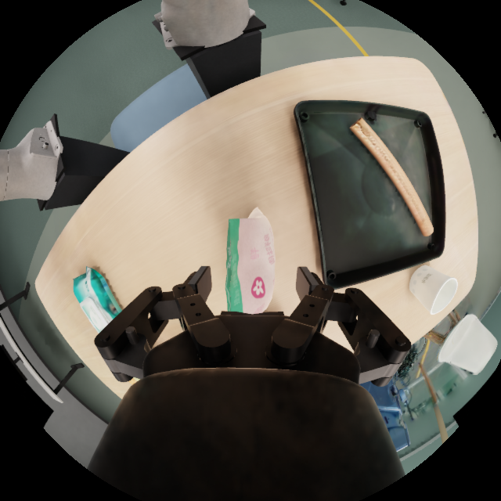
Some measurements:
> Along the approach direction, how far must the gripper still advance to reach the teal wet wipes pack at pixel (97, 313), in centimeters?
7 centimeters or so.
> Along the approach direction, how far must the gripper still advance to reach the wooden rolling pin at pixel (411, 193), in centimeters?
10 centimeters or so.
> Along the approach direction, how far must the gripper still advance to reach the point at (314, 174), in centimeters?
12 centimeters or so.
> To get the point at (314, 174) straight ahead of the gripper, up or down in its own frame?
To aim directly at the point at (314, 174), the end effector must shift, in its own frame, up.
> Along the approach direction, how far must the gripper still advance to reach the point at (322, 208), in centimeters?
12 centimeters or so.
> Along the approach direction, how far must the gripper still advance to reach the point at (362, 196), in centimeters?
12 centimeters or so.
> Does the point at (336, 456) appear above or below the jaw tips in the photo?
In the photo, the point at (336, 456) is below the jaw tips.
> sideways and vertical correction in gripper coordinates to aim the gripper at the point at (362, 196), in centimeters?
Go 17 centimeters to the right and 7 centimeters up.
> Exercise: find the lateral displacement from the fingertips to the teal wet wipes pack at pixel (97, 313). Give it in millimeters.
Estimate: 307 millimeters to the left.
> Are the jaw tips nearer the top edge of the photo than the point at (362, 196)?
No.
